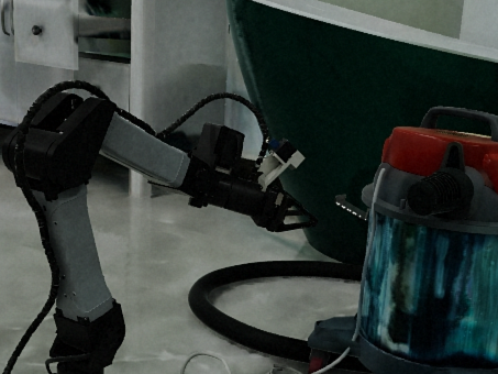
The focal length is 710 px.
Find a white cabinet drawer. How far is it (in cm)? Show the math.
Position in the image: (58, 29)
Endpoints: (14, 25), (130, 33)
Size in pixels = sqrt((130 - 14)**2 + (33 - 25)**2) = 116 px
True size ~ 34.6 cm
Distance from the camera = focal length * true size / size in pixels = 710 * 34.6 / 116 = 211.8 cm
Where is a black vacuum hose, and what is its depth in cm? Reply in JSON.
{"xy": [220, 323], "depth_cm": 131.1}
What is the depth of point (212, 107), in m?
2.514
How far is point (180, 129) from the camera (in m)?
2.401
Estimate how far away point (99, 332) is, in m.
0.968
